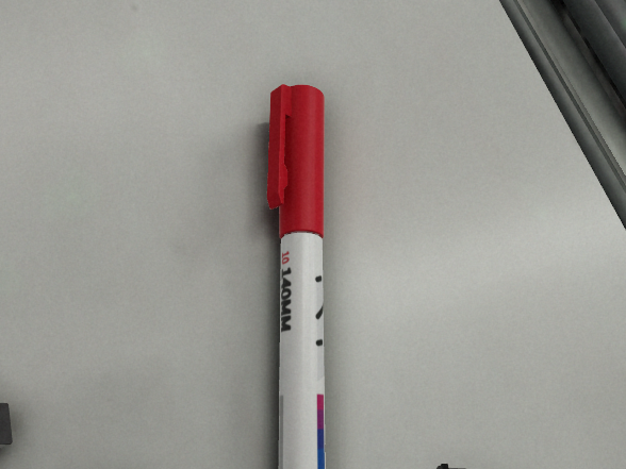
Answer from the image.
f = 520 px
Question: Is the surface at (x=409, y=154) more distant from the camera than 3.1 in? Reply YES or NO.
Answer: YES.

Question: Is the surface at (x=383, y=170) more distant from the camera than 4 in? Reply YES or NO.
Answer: YES.

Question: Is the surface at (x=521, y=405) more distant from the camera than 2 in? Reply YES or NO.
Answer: YES.

